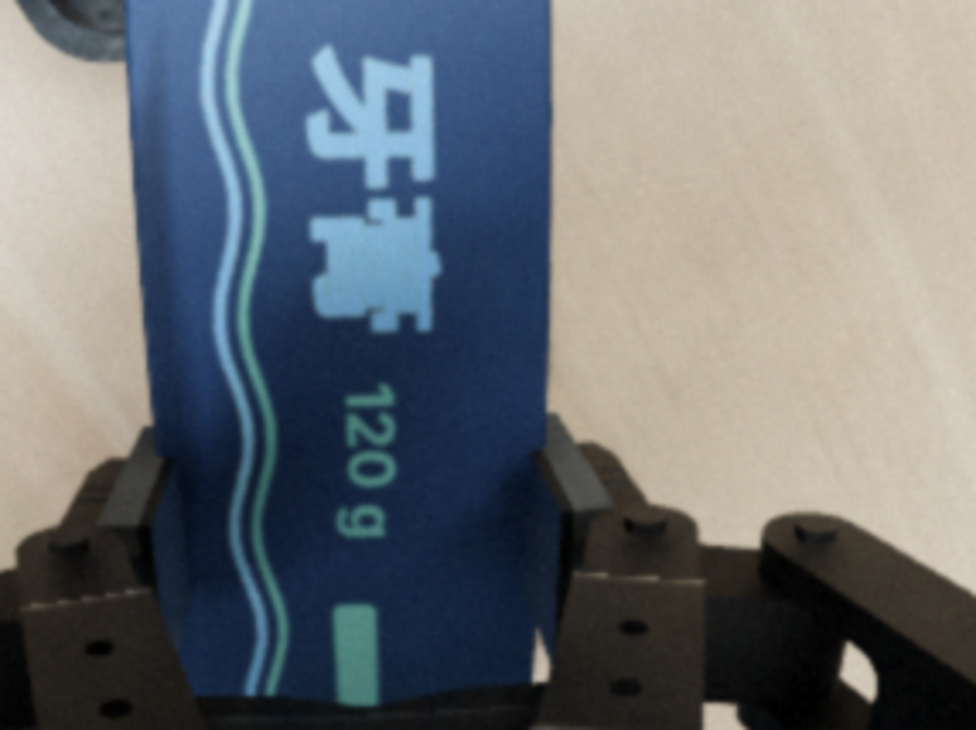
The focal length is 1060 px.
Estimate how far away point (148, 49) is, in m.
0.125
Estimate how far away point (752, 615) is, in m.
0.103
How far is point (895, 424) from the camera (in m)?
0.253
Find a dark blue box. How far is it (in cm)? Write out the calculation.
Position in the image: (308, 257)
Edge pixels: (143, 309), (549, 293)
Size in pixels = √((549 - 143)² + (309 - 293)²) = 406 px
Physical size ≈ 5.1 cm
Distance from the camera = focal length × physical size / size in pixels = 1060 × 5.1 / 406 = 13.3 cm
